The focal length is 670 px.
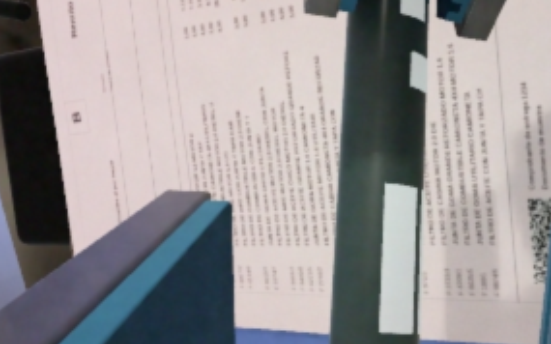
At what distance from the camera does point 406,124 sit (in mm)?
117

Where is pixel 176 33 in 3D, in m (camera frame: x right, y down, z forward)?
(-0.043, -0.061, 0.303)

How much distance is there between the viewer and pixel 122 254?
0.213 feet

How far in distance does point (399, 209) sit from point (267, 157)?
0.17 metres

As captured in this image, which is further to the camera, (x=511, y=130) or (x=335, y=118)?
(x=335, y=118)

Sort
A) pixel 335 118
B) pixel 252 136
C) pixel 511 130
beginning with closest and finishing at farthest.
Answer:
pixel 511 130
pixel 335 118
pixel 252 136

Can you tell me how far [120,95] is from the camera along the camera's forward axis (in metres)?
0.33

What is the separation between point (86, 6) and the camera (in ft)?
1.09

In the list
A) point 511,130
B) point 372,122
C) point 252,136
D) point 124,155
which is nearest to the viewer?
point 372,122

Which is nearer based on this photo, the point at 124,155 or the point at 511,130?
the point at 511,130

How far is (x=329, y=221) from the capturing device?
27.0 centimetres

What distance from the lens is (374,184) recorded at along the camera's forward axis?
0.375 ft

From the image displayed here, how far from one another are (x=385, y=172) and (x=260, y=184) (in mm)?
174

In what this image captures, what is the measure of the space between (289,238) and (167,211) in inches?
8.10

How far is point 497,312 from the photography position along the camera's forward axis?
0.767ft

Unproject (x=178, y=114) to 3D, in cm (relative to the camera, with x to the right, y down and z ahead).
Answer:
(-4.3, -2.6, 30.8)

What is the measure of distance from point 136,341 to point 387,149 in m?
0.07

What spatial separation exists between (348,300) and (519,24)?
14.7 centimetres

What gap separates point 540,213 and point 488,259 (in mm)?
26

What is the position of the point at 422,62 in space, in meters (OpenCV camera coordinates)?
(0.027, -0.020, 0.121)

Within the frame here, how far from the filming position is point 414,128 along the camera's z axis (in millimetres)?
118

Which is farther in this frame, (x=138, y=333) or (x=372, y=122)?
(x=372, y=122)

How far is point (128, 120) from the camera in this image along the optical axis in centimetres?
32.6
